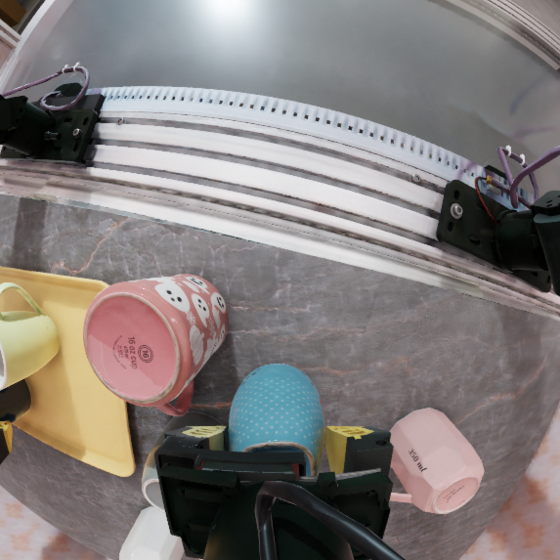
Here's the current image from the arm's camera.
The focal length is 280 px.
<question>At what distance from the camera does the pink mug at pixel column 419, row 465 appear (inches)? Answer in a sentence.</question>
<answer>Its depth is about 8.0 inches.</answer>
<question>Is the surface at column 195, row 302 farther from the camera than the surface at column 37, row 245?</question>
<answer>Nope</answer>
<question>Not the pixel distance, the real one: how far is the yellow-green mug at pixel column 10, row 337 from the pink mug at pixel column 419, row 465 (inches)? Tell me briefly.</question>
<answer>Just about 16.5 inches.</answer>
<question>What depth does the camera see the yellow-green mug at pixel column 10, row 337 at (inches)? Answer in a sentence.</question>
<answer>Its depth is about 7.5 inches.</answer>
<question>Depth check: which is nearer the camera, the surface at column 405, row 475 or the surface at column 548, row 207? Answer in a sentence.</question>
<answer>I'd say the surface at column 548, row 207.</answer>
<question>From the camera, how far is the surface at column 61, row 350 (inches)? Answer in a sentence.</question>
<answer>The surface at column 61, row 350 sits about 11.1 inches away.</answer>
<question>In this photo, does the surface at column 256, row 537 lie less than 5.5 inches from the point the shot was taken from?</question>
<answer>Yep</answer>
<question>So how far away from us is the surface at column 54, row 303 in this picture (inches)? Answer in a sentence.</question>
<answer>That's 10.9 inches.</answer>
